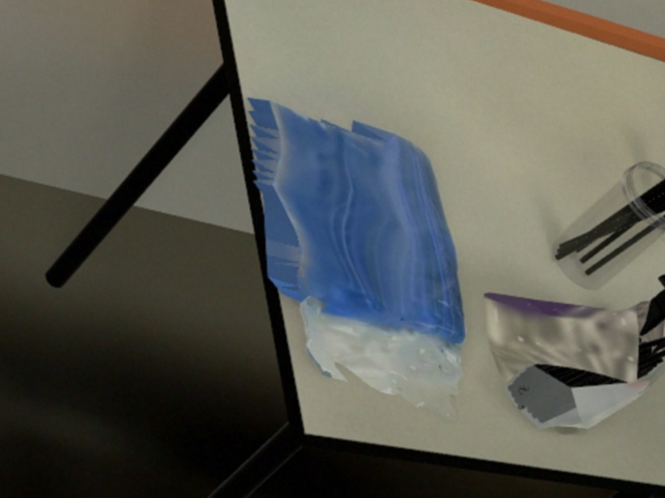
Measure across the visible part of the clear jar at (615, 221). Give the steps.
True size ≈ 9.5 cm
Opposite edges: (596, 200), (644, 252)
Size in pixels = √((644 − 596)² + (252 − 200)²) = 71 px
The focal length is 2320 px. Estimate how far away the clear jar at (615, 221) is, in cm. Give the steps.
Depth = focal length × true size / size in pixels = 2320 × 9.5 / 71 = 310.4 cm
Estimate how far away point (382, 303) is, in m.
2.907
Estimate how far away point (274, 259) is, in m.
2.885
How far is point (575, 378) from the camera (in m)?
2.985
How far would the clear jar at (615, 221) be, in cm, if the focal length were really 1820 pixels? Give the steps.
Depth = focal length × true size / size in pixels = 1820 × 9.5 / 71 = 243.5 cm
